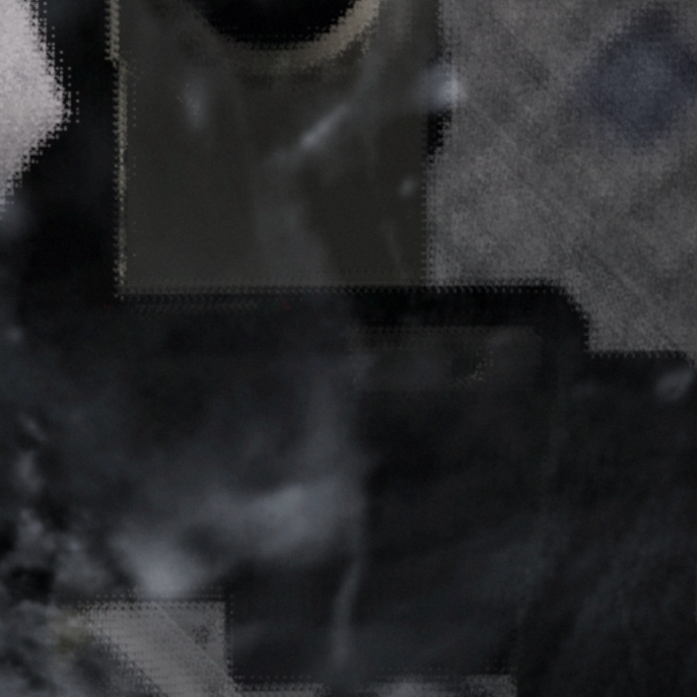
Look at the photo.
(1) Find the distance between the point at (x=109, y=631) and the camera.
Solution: 6.7 centimeters.
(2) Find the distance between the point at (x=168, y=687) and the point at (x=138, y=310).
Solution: 3.2 centimeters.
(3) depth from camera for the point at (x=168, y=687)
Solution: 6.9 centimeters.
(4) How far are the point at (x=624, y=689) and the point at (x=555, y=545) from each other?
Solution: 1.6 centimeters.
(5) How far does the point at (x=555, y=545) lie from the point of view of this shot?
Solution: 6.7 centimeters.
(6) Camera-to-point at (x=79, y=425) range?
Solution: 5.9 centimeters.
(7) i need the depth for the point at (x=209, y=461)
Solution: 6.1 centimeters.
